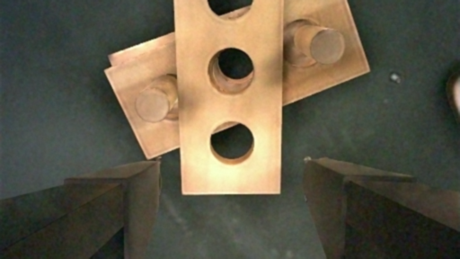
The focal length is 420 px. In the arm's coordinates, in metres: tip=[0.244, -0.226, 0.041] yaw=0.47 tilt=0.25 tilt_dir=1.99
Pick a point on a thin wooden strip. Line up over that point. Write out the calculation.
Thin wooden strip: pixel (205, 106)
Going straight down, the gripper lands at: (231, 142)
Offset right in the image ≈ -0.008 m
Offset up in the image ≈ 0.016 m
Image right, in the arm's axes = (cos(yaw), sin(yaw)) = (cos(0.47), sin(0.47)) = (0.892, 0.453)
Image up, in the arm's axes = (-sin(yaw), cos(yaw)) = (-0.453, 0.892)
Move = offset right × image right + offset up × image up = -0.008 × (0.892, 0.453) + 0.016 × (-0.453, 0.892) = (-0.014, 0.011) m
Target = tip + move = (0.244, -0.226) + (-0.014, 0.011) = (0.230, -0.215) m
Length of the move = √((-0.014)² + 0.011²) = 0.018 m
Lined up before the move (within 0.02 m)? 0.018 < 0.02, so yes
